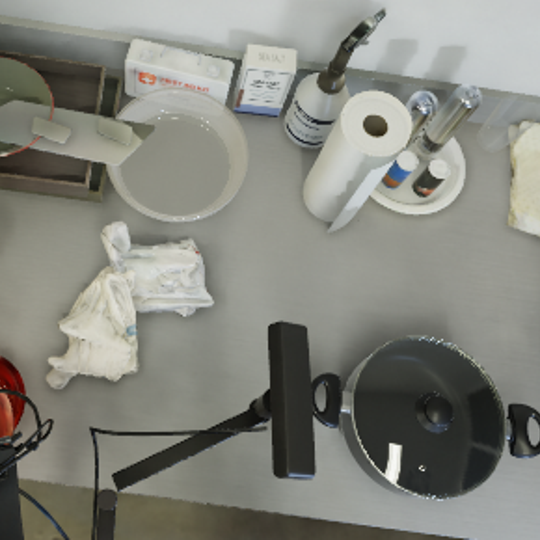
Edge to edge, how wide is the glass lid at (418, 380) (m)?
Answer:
Roughly 0.25 m
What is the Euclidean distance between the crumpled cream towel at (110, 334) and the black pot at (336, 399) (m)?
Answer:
Roughly 0.38 m
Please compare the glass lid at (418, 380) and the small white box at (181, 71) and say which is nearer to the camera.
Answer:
The glass lid
